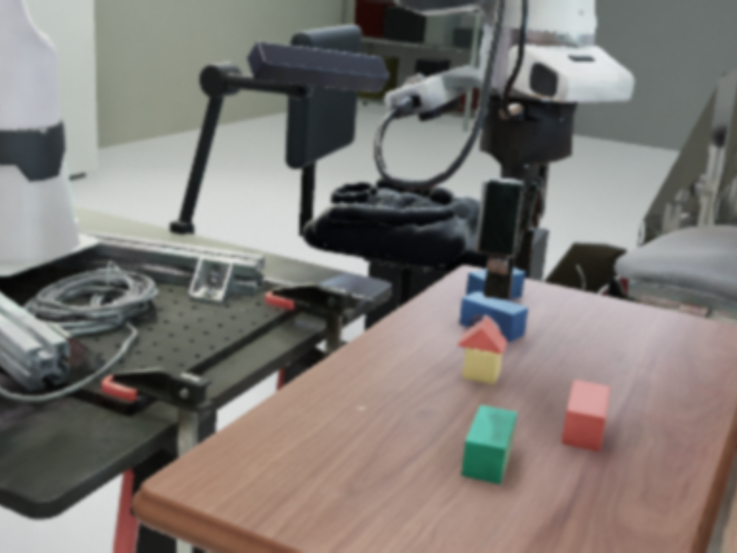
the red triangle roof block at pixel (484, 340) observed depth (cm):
79.9
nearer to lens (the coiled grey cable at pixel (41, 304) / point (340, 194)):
coiled grey cable at pixel (41, 304)
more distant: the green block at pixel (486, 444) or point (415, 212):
point (415, 212)
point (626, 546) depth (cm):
59.8
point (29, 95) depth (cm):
94.0
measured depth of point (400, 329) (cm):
91.4
